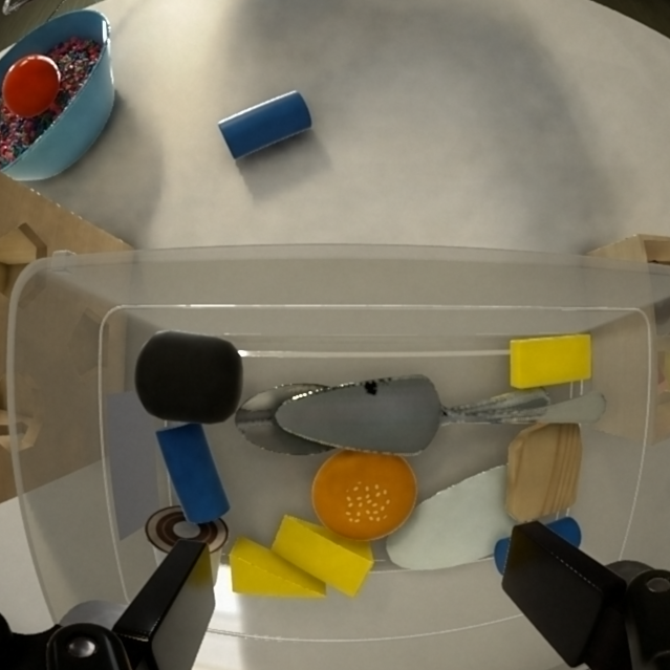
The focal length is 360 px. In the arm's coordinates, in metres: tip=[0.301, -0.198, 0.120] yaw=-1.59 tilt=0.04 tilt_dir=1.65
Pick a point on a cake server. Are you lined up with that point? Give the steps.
Cake server: pixel (394, 420)
Where the gripper would land: (342, 445)
Error right in the picture ≈ 0.029 m
Error up in the picture ≈ 0.017 m
Picture right, in the arm's axes = (cos(yaw), sin(yaw)) = (cos(-1.59), sin(-1.59)) = (-0.019, -1.000)
Picture up, in the arm's axes = (-sin(yaw), cos(yaw)) = (1.000, -0.019)
Move = error right * picture right + error up * picture up = 0.029 * (-0.019, -1.000) + 0.017 * (1.000, -0.019) = (0.016, -0.029) m
Goal = tip + move = (0.301, -0.198) + (0.016, -0.029) = (0.317, -0.227) m
Length of the move = sqrt(0.016^2 + (-0.029)^2) = 0.033 m
Lined up (within 0.02 m)? 0.033 >= 0.02, so no
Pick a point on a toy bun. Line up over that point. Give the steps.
Toy bun: pixel (360, 498)
Where the gripper would land: (342, 445)
Error right in the picture ≈ 0.010 m
Error up in the picture ≈ -0.027 m
Picture right, in the arm's axes = (cos(yaw), sin(yaw)) = (cos(-1.59), sin(-1.59)) = (-0.019, -1.000)
Picture up, in the arm's axes = (-sin(yaw), cos(yaw)) = (1.000, -0.019)
Move = error right * picture right + error up * picture up = 0.010 * (-0.019, -1.000) + (-0.027) * (1.000, -0.019) = (-0.027, -0.009) m
Goal = tip + move = (0.301, -0.198) + (-0.027, -0.009) = (0.274, -0.207) m
Length of the move = sqrt((-0.027)^2 + (-0.009)^2) = 0.028 m
Lined up before moving (within 0.02 m)? 0.028 >= 0.02, so no
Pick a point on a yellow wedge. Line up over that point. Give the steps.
Yellow wedge: pixel (297, 547)
Where the gripper would land: (342, 445)
Error right in the picture ≈ -0.027 m
Error up in the picture ≈ -0.067 m
Picture right, in the arm's axes = (cos(yaw), sin(yaw)) = (cos(-1.59), sin(-1.59)) = (-0.019, -1.000)
Picture up, in the arm's axes = (-sin(yaw), cos(yaw)) = (1.000, -0.019)
Move = error right * picture right + error up * picture up = -0.027 * (-0.019, -1.000) + (-0.067) * (1.000, -0.019) = (-0.066, 0.028) m
Goal = tip + move = (0.301, -0.198) + (-0.066, 0.028) = (0.235, -0.170) m
Length of the move = sqrt((-0.066)^2 + 0.028^2) = 0.072 m
Lined up before moving (within 0.02 m)? 0.072 >= 0.02, so no
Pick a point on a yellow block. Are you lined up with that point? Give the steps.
Yellow block: pixel (548, 361)
Where the gripper would land: (342, 445)
Error right in the picture ≈ 0.128 m
Error up in the picture ≈ 0.045 m
Picture right, in the arm's axes = (cos(yaw), sin(yaw)) = (cos(-1.59), sin(-1.59)) = (-0.019, -1.000)
Picture up, in the arm's axes = (-sin(yaw), cos(yaw)) = (1.000, -0.019)
Move = error right * picture right + error up * picture up = 0.128 * (-0.019, -1.000) + 0.045 * (1.000, -0.019) = (0.043, -0.129) m
Goal = tip + move = (0.301, -0.198) + (0.043, -0.129) = (0.344, -0.327) m
Length of the move = sqrt(0.043^2 + (-0.129)^2) = 0.136 m
Lined up (within 0.02 m)? 0.136 >= 0.02, so no
